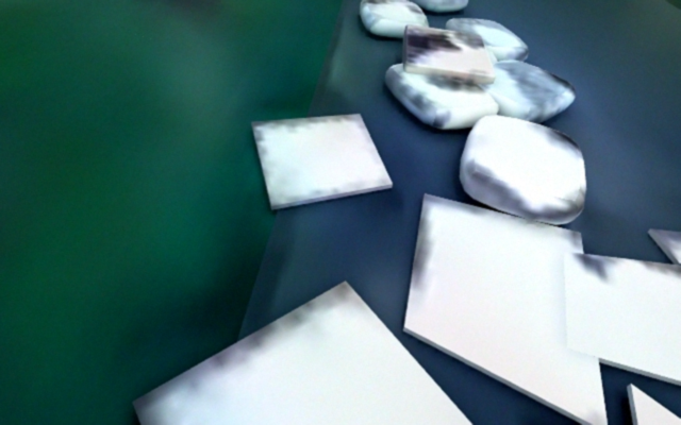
As the crow flies, the flat white square @ column 326, row 163 to the surface at column 319, row 185 is 2.2cm.
From the lens, the surface at column 319, row 185 is about 23.5cm away.
Between the surface at column 648, row 55 and the flat white square @ column 326, row 163, the one lying at greater depth is the surface at column 648, row 55.
A straight line from the surface at column 576, row 120 to the surface at column 648, row 55 would be 22.6cm long.
In this image, the depth of the surface at column 349, row 257 is roughly 20.3cm.
In this image, the depth of the surface at column 576, row 120 is roughly 33.4cm.
The camera is separated from the surface at column 441, row 278 by 19.5cm.
Of the two, the surface at column 284, row 137 and the surface at column 590, row 308, the farther is the surface at column 284, row 137.
